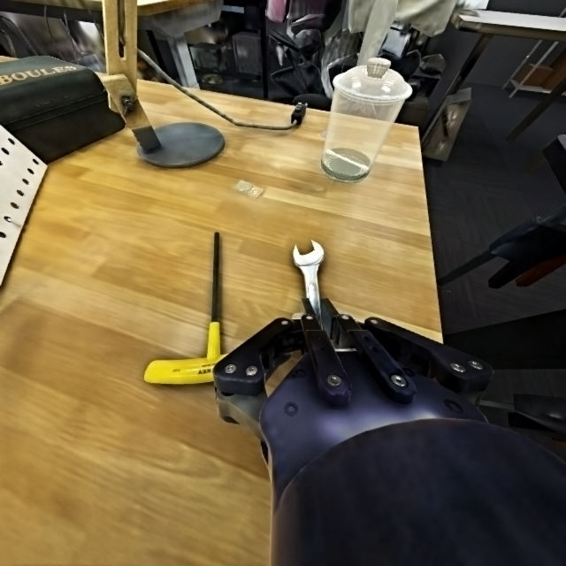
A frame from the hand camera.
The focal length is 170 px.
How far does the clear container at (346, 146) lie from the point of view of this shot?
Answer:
approximately 23.2 centimeters
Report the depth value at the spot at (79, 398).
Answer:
approximately 13.8 centimeters
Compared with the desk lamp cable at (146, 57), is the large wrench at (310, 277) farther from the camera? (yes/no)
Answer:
no
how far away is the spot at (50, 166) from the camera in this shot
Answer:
approximately 27.6 centimeters
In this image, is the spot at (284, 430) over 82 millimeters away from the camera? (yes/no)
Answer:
no
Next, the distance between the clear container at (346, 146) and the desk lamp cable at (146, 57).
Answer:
approximately 29.9 centimeters
